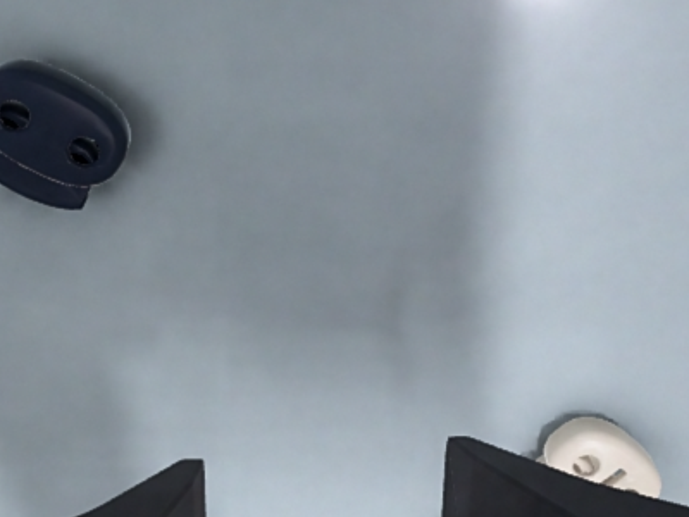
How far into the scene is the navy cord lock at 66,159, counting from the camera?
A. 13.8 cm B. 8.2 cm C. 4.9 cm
A
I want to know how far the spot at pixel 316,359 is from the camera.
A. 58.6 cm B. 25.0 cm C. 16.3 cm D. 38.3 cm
C
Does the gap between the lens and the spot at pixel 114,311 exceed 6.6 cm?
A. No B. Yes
B
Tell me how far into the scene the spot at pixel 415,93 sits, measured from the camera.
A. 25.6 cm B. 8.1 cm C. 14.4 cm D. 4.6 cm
C
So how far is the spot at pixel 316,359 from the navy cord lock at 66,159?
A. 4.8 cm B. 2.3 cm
A
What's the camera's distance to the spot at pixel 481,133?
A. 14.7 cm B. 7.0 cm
A
